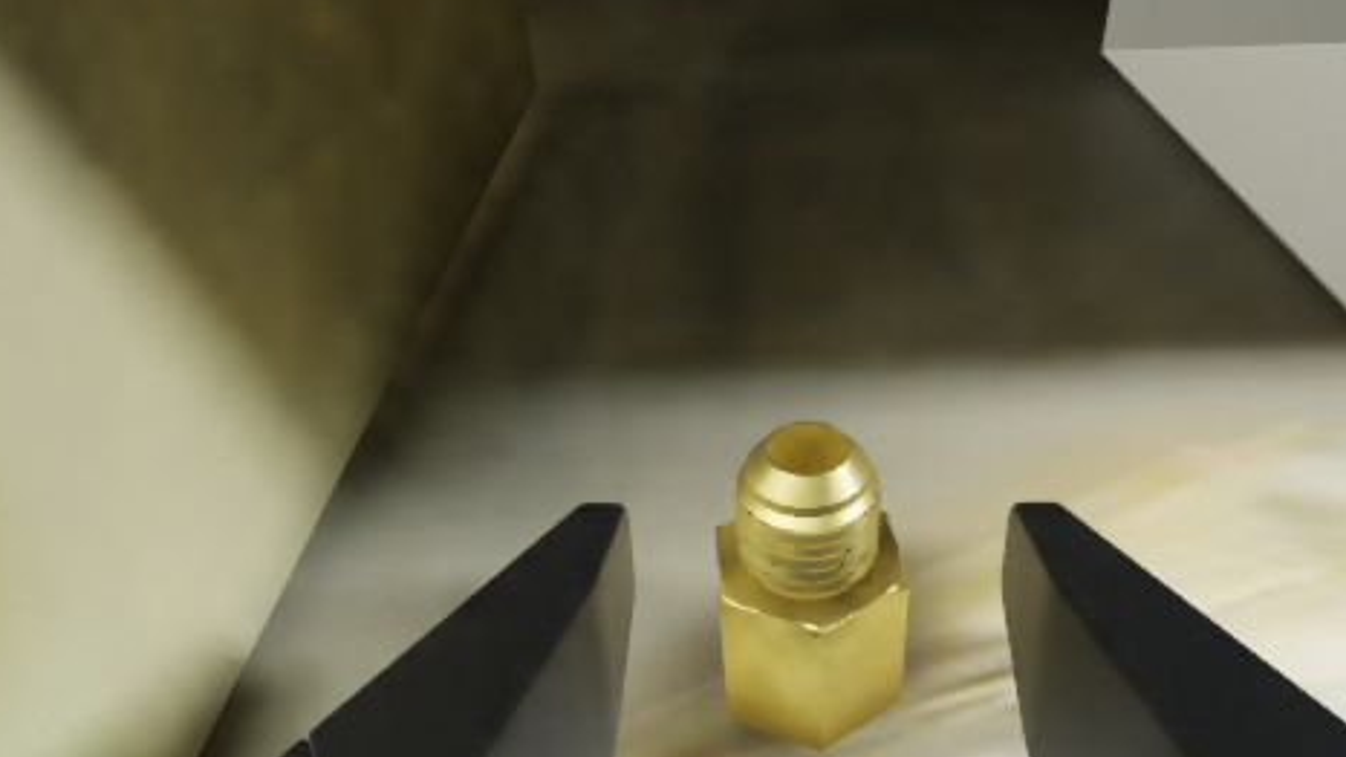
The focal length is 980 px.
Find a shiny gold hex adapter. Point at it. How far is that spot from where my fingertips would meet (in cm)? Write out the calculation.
Where the fingertips would meet: at (818, 552), depth ≈ 9.1 cm
Shiny gold hex adapter: at (833, 616), depth ≈ 9.2 cm
Ahead = object depth - fingertip depth = 9.2 - 9.1 = 0.1 cm
Right of the fingertips ≈ 0.1 cm
Down from the fingertips ≈ 0.6 cm
Total distance = sqrt(ahead^2 + right^2 + down^2) = sqrt(0.1^2 + 0.1^2 + 0.6^2) = 0.6 cm
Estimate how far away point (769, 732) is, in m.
0.103
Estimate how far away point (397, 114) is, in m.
0.163
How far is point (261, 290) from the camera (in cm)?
11.8
